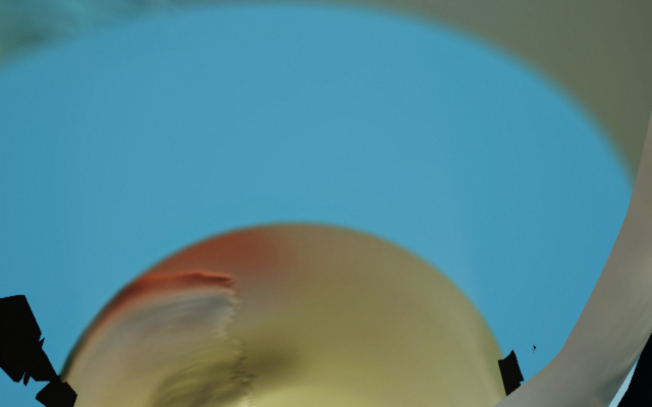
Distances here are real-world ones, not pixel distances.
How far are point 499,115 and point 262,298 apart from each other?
61 millimetres

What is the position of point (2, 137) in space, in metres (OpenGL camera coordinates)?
(-0.032, 0.006, -0.053)

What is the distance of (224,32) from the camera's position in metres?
0.063

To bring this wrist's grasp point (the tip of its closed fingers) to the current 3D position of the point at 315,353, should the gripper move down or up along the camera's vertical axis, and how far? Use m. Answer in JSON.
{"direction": "down", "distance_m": 0.018}

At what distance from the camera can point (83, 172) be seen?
0.210 feet

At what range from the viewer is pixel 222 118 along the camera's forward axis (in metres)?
0.072

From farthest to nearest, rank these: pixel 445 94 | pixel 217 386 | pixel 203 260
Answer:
1. pixel 217 386
2. pixel 203 260
3. pixel 445 94

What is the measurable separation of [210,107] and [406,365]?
0.066m

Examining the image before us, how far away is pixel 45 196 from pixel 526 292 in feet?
0.180

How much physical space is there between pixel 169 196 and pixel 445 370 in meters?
0.055

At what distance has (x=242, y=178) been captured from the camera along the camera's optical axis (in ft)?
0.262

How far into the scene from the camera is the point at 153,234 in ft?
0.256

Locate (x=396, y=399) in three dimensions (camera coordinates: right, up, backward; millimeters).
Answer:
(15, -43, -120)

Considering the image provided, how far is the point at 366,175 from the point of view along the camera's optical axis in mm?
78

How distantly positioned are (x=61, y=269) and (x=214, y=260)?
0.027 meters

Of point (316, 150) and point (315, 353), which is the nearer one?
point (316, 150)

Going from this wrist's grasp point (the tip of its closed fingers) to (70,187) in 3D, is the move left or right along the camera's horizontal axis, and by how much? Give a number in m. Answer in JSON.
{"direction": "left", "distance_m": 0.024}

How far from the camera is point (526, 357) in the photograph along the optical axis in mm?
63

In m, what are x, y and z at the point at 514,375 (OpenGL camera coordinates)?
(0.023, -0.021, -0.067)

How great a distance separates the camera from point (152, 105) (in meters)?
0.066

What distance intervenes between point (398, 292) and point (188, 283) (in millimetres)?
35

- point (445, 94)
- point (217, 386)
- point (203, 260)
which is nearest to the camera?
point (445, 94)

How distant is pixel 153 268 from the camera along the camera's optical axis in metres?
0.081

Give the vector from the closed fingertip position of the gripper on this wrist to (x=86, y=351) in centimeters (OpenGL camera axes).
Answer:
(-2.7, -0.5, -0.1)

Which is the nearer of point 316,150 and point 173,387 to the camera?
point 316,150

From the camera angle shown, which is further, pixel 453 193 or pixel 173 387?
pixel 173 387

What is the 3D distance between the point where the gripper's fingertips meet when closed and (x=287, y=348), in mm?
46
